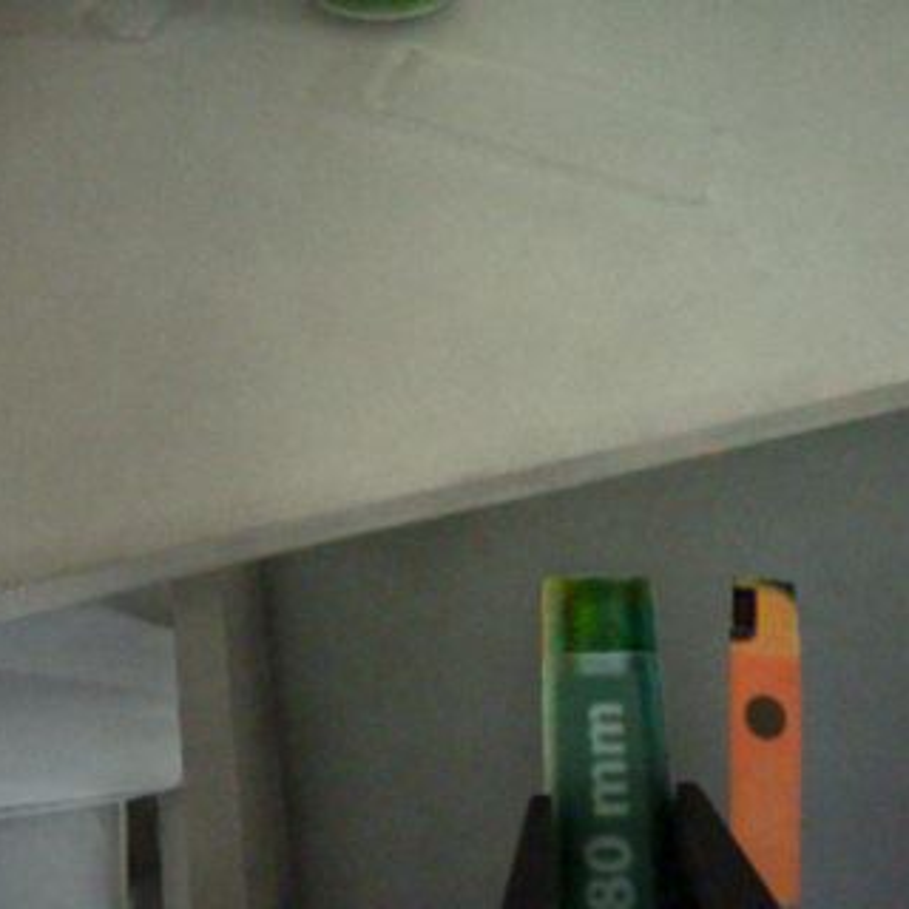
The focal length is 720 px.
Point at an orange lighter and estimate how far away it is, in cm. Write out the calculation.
Pixel: (757, 654)
Edges: (730, 741), (800, 741)
Size in pixels = 800 - 730 = 70 px
Actual size ≈ 1.8 cm
Distance = focal length * actual size / size in pixels = 720 * 1.8 / 70 = 18.5 cm
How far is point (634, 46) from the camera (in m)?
0.184
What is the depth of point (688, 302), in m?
0.155
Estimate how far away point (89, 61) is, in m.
0.184
